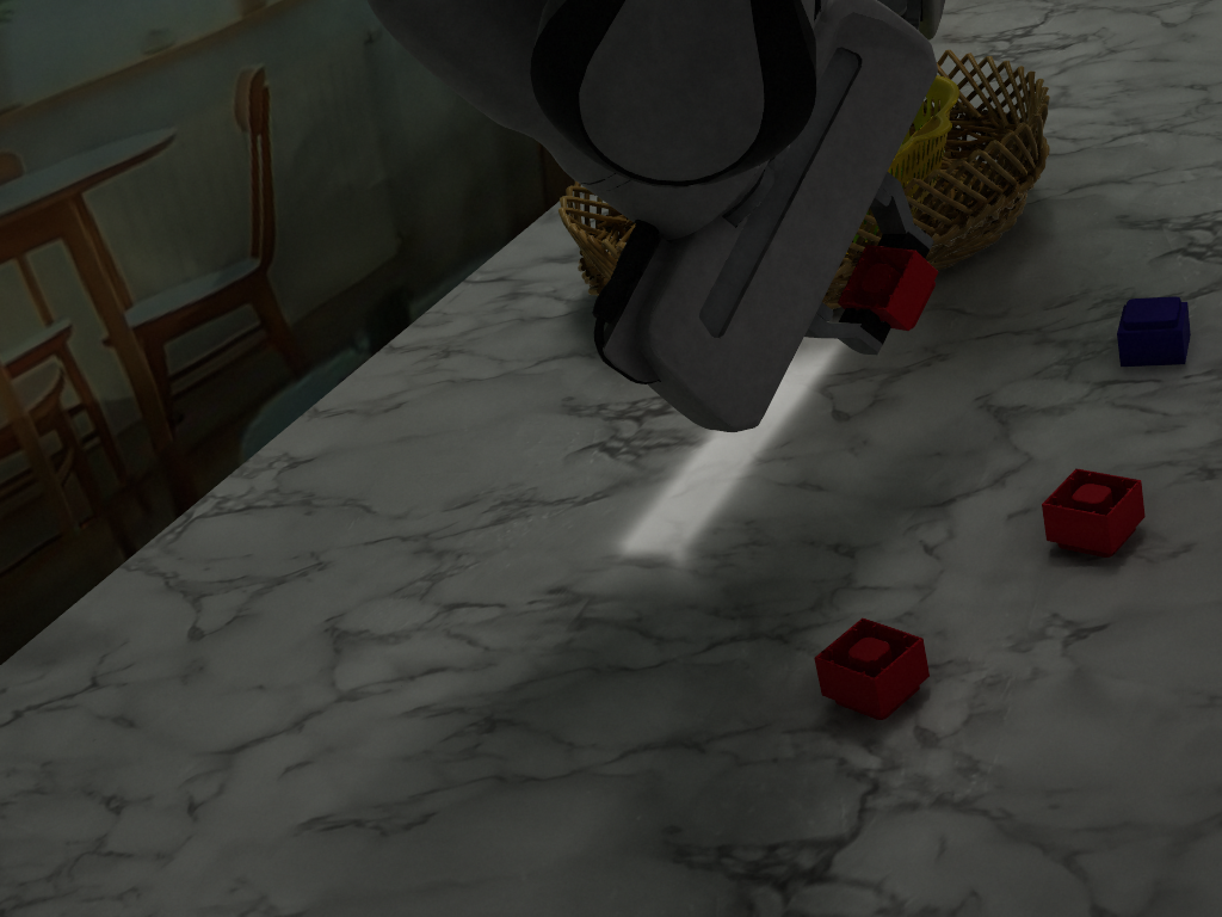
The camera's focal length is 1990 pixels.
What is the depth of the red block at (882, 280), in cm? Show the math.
Actual size ≈ 3.7 cm
Endpoints: (855, 267), (926, 303)
Apparent size = √((926 - 855)² + (303 - 267)²) = 80 px
Depth = focal length · actual size / apparent size = 1990 · 3.7 / 80 = 92.0 cm
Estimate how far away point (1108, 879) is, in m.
0.695
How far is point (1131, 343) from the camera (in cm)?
99.8
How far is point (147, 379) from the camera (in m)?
1.423
